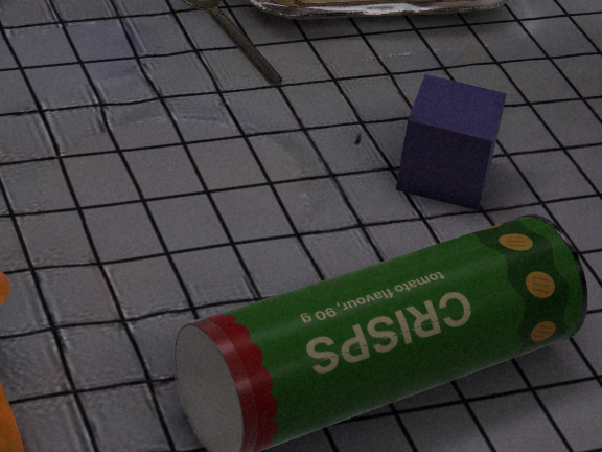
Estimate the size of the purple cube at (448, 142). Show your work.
Actual span ≈ 7.2 cm
Edges: (435, 199), (463, 82)
Span in pixels = √((463 − 435)² + (199 − 82)²) = 120 px
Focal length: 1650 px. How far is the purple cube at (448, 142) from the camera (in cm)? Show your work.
Distance = focal length × actual span ÷ span in pixels = 1650 × 7.2 ÷ 120 = 99.0 cm
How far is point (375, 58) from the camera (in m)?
1.090
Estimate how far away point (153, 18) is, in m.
1.100
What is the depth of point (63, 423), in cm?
80.7
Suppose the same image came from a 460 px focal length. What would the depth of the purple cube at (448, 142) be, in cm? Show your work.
Distance = focal length × actual span ÷ span in pixels = 460 × 7.2 ÷ 120 = 27.6 cm
